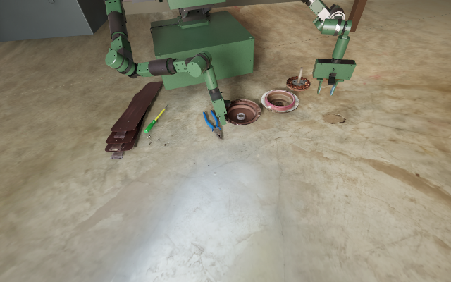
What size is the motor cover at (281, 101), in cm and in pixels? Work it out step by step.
True size ≈ 19.3 cm
Edges: (260, 101), (299, 101)
Apparent size = 299 - 260 = 39 px
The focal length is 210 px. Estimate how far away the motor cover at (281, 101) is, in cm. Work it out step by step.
Depth = focal length * true size / apparent size = 210 * 19.3 / 39 = 103.9 cm
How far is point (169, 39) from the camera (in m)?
1.121
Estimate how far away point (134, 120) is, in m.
1.029
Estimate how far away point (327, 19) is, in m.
0.787
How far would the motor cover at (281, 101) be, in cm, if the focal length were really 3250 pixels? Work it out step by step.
Depth = focal length * true size / apparent size = 3250 * 19.3 / 39 = 1608.3 cm
